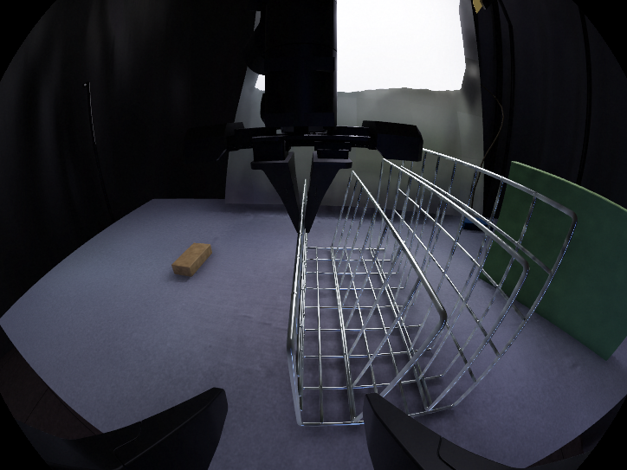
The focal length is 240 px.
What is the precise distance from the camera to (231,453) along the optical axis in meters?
0.10

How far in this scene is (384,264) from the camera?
30.5 cm

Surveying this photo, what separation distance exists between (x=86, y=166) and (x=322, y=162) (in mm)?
1825

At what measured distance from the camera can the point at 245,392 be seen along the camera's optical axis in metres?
0.15

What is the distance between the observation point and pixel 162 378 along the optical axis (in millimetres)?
147

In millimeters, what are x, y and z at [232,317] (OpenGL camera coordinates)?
(-80, -81, -220)

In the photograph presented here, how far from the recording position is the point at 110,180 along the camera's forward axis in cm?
126.5

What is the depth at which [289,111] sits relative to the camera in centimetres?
15.1

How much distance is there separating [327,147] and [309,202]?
0.153ft

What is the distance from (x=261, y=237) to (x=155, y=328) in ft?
0.70

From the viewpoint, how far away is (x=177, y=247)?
0.34 meters

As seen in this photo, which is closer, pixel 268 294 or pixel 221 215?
pixel 268 294

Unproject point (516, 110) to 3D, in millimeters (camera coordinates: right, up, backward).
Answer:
(755, 467, -588)

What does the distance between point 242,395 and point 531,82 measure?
3.783ft

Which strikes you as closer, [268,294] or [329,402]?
[329,402]

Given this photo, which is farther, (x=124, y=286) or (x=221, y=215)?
(x=221, y=215)

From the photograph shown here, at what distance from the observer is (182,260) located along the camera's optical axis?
27.8 cm
